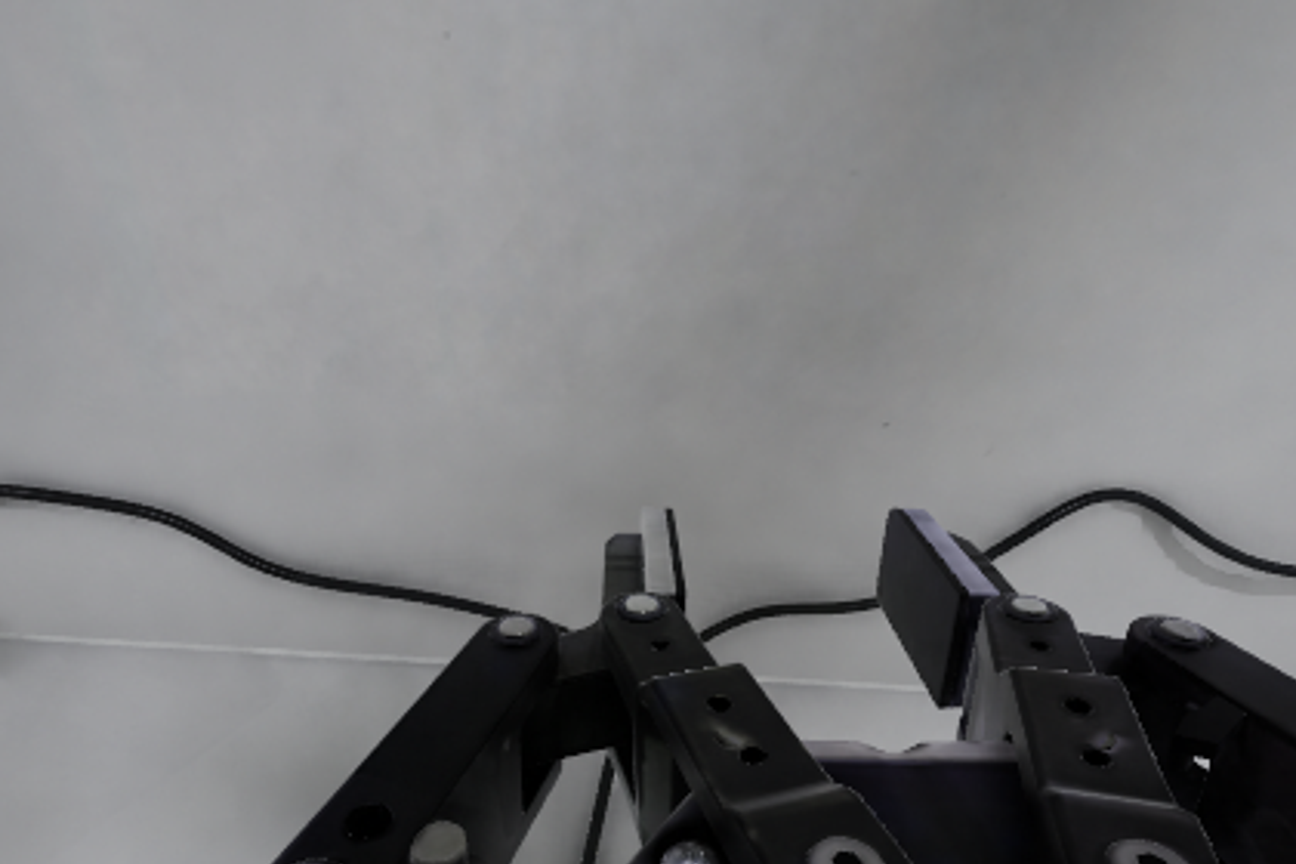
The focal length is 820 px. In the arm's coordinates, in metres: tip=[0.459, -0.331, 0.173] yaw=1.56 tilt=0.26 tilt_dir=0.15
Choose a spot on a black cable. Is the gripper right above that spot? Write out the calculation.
Black cable: at (1010, 544)
Going straight down, the gripper lands at: (672, 202)
Offset right in the picture ≈ 0.188 m
Offset up in the picture ≈ -0.184 m
Picture right, in the arm's axes = (cos(yaw), sin(yaw)) = (cos(1.56), sin(1.56)) = (0.011, 1.000)
Picture up, in the arm's axes = (-sin(yaw), cos(yaw)) = (-1.000, 0.011)
Move = offset right · picture right + offset up · picture up = 0.188 · (0.011, 1.000) + (-0.184) · (-1.000, 0.011) = (0.186, 0.186) m
New position = tip + move = (0.459, -0.331) + (0.186, 0.186) = (0.645, -0.145) m
Distance to move = √(0.186² + 0.186²) = 0.263 m
Lined up (within 0.02 m)? 0.263 ≥ 0.02, so no
